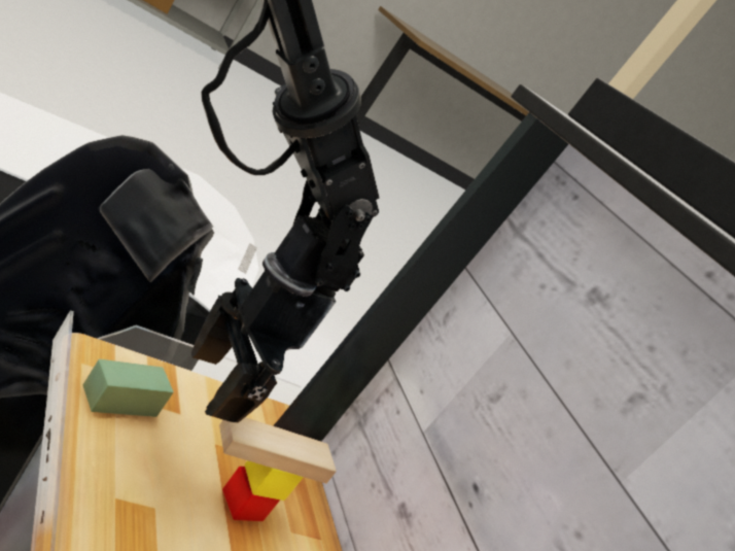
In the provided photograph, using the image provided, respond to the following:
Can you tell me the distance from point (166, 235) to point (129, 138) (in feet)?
0.324

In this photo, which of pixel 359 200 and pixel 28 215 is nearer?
pixel 359 200

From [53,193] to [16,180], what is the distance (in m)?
0.257

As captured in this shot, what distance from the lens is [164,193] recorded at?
69.0 cm

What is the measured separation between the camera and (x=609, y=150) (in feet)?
1.518

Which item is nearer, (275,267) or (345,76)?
(345,76)

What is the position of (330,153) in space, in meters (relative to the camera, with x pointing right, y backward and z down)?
(-0.022, -0.428, -0.070)

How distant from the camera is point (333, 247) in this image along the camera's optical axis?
46.4 cm

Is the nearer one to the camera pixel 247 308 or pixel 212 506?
pixel 247 308

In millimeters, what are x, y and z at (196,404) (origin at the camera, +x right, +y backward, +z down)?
(-150, -635, 113)

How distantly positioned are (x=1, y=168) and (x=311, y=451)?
0.554 metres

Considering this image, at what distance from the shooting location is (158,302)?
2.552ft

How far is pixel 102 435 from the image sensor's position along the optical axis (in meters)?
0.535

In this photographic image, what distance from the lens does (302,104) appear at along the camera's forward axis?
396 millimetres

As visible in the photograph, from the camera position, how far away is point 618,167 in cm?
45.2

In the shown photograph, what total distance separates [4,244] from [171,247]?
0.156 m

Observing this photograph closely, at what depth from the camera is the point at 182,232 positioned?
0.712m
